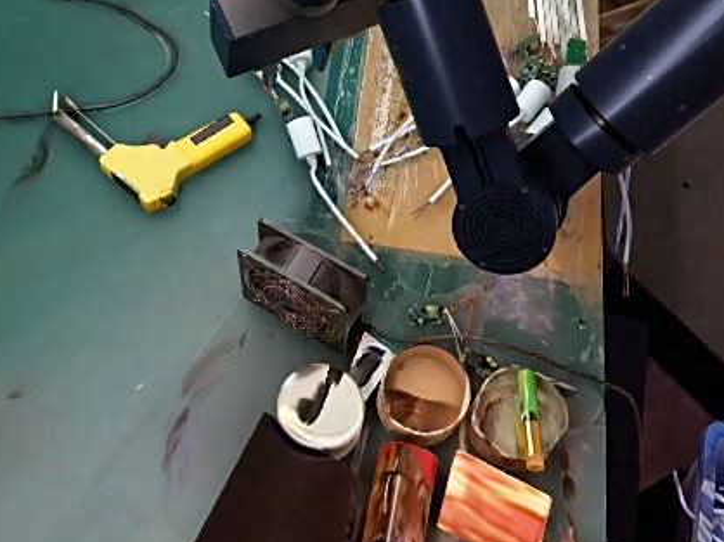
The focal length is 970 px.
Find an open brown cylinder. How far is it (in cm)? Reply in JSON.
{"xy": [423, 404], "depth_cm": 89.8}
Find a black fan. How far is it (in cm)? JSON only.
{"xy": [316, 296], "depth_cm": 86.2}
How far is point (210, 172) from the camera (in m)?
1.06
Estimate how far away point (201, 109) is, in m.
1.10
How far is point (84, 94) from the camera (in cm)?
111.7
